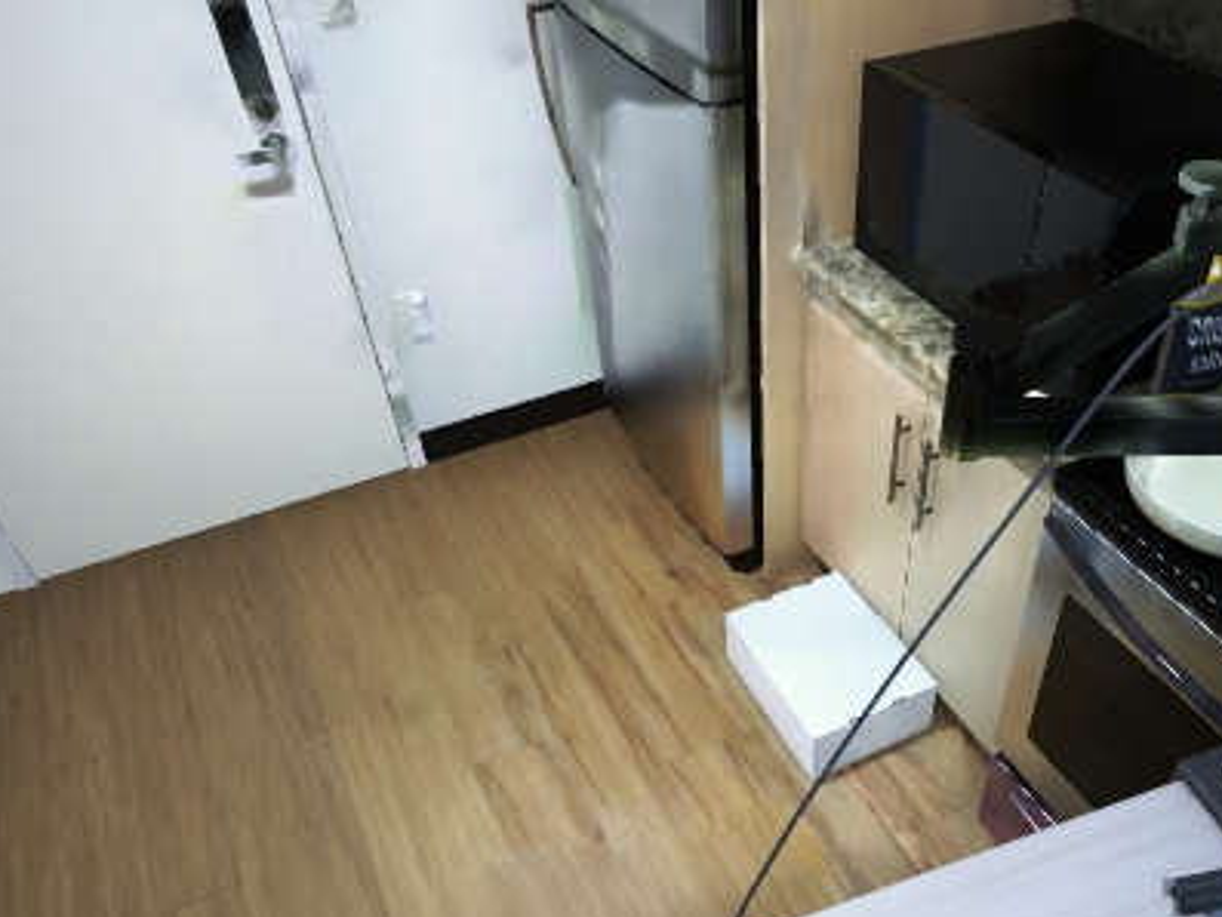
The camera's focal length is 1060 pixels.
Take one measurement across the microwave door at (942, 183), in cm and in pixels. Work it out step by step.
True size ≈ 33.7 cm
Edge pixels: (914, 292), (964, 104)
Apparent size = sqrt((964 - 914)^2 + (292 - 104)^2) = 195 px
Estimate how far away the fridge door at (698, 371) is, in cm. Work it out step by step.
True size ≈ 105.5 cm
Edge pixels: (633, 59), (737, 553)
Apparent size = sqrt((737 - 633)^2 + (553 - 59)^2) = 505 px
Distance from the camera = focal length * true size / apparent size = 1060 * 105.5 / 505 = 221.4 cm
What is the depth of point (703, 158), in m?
1.872
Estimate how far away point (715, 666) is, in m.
2.397
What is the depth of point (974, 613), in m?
1.958
